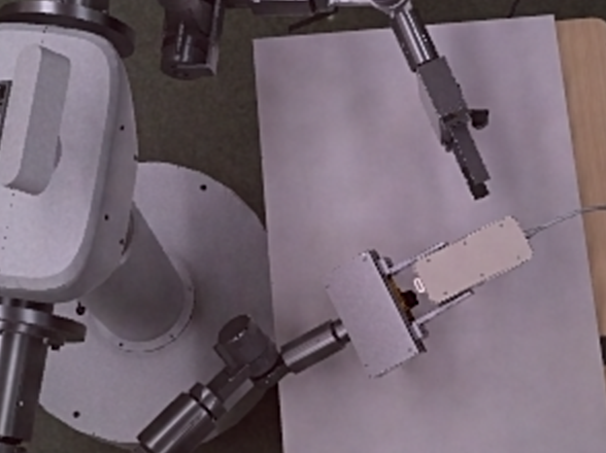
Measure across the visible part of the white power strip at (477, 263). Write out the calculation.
True size ≈ 7.1 cm
Opposite edges: (464, 236), (486, 281)
Apparent size = √((486 − 464)² + (281 − 236)²) = 50 px
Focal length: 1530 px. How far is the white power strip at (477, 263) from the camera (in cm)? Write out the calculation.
Distance = focal length × true size ÷ apparent size = 1530 × 7.1 ÷ 50 = 217.3 cm
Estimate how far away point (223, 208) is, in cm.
276.9
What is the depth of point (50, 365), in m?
2.702
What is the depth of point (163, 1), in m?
2.168
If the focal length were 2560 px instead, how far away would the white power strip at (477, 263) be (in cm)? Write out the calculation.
Distance = focal length × true size ÷ apparent size = 2560 × 7.1 ÷ 50 = 363.5 cm
